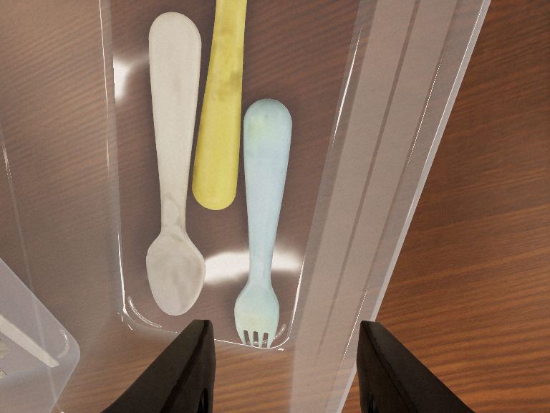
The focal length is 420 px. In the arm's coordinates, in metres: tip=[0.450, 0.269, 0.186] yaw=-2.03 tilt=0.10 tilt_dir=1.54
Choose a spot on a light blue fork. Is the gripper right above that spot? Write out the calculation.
Light blue fork: pixel (268, 189)
Where the gripper would land: (305, 151)
Offset right in the image: about -0.017 m
Offset up in the image: about -0.017 m
Image right, in the arm's axes = (cos(yaw), sin(yaw)) = (cos(-2.03), sin(-2.03)) = (-0.443, -0.896)
Image up, in the arm's axes = (-sin(yaw), cos(yaw)) = (0.896, -0.443)
Move = offset right * image right + offset up * image up = -0.017 * (-0.443, -0.896) + (-0.017) * (0.896, -0.443) = (-0.008, 0.023) m
Target = tip + move = (0.450, 0.269) + (-0.008, 0.023) = (0.442, 0.292) m
Length of the move = sqrt((-0.008)^2 + 0.023^2) = 0.024 m
Lined up (within 0.02 m)? 0.024 >= 0.02, so no
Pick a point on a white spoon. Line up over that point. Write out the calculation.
White spoon: pixel (182, 49)
Where the gripper would land: (305, 151)
Offset right in the image: about -0.052 m
Offset up in the image: about 0.047 m
Image right, in the arm's axes = (cos(yaw), sin(yaw)) = (cos(-2.03), sin(-2.03)) = (-0.443, -0.896)
Image up, in the arm's axes = (-sin(yaw), cos(yaw)) = (0.896, -0.443)
Move = offset right * image right + offset up * image up = -0.052 * (-0.443, -0.896) + 0.047 * (0.896, -0.443) = (0.065, 0.026) m
Target = tip + move = (0.450, 0.269) + (0.065, 0.026) = (0.515, 0.295) m
Length of the move = sqrt(0.065^2 + 0.026^2) = 0.070 m
Lined up before moving (within 0.02 m)? 0.070 >= 0.02, so no
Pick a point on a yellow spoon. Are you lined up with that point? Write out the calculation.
Yellow spoon: pixel (226, 129)
Where the gripper would land: (305, 151)
Offset right in the image: about -0.036 m
Offset up in the image: about 0.012 m
Image right, in the arm's axes = (cos(yaw), sin(yaw)) = (cos(-2.03), sin(-2.03)) = (-0.443, -0.896)
Image up, in the arm's axes = (-sin(yaw), cos(yaw)) = (0.896, -0.443)
Move = offset right * image right + offset up * image up = -0.036 * (-0.443, -0.896) + 0.012 * (0.896, -0.443) = (0.027, 0.027) m
Target = tip + move = (0.450, 0.269) + (0.027, 0.027) = (0.477, 0.296) m
Length of the move = sqrt(0.027^2 + 0.027^2) = 0.038 m
Lined up (within 0.02 m)? 0.038 >= 0.02, so no
